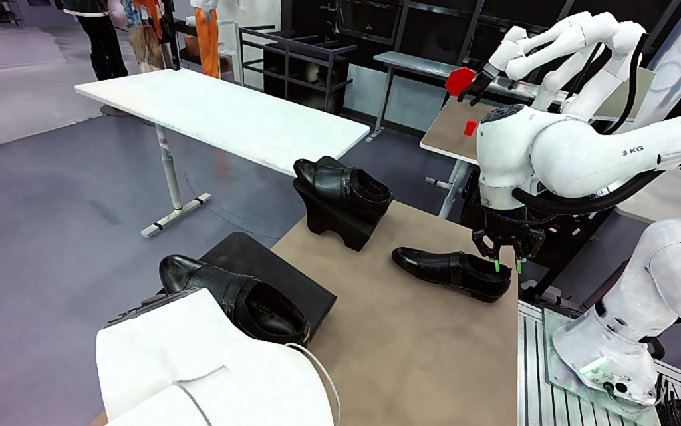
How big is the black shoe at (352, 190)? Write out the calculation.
Real span ≈ 27.3 cm
Edge pixels: (295, 161), (388, 208)
Apparent span = √((388 − 295)² + (208 − 161)²) = 104 px
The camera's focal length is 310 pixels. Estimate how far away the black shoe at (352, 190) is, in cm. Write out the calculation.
Depth = focal length × real span ÷ apparent span = 310 × 27.3 ÷ 104 = 81.4 cm
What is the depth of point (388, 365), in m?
0.583
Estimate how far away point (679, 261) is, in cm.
55.5
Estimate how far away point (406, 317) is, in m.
0.675
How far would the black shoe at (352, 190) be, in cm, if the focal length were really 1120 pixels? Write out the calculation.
Depth = focal length × real span ÷ apparent span = 1120 × 27.3 ÷ 104 = 294.0 cm
